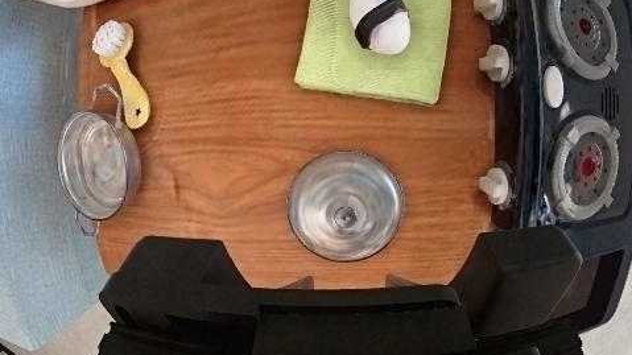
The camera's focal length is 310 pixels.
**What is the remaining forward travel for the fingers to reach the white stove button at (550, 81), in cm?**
7.6

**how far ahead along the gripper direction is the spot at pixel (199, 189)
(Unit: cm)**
9.0

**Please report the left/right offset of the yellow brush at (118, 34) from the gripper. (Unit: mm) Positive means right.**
-189

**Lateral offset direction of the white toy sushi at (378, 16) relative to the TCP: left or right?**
right

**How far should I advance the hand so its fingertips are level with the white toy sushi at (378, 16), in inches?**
3.5

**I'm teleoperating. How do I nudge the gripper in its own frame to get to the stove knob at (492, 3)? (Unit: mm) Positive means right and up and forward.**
104, 143, 109

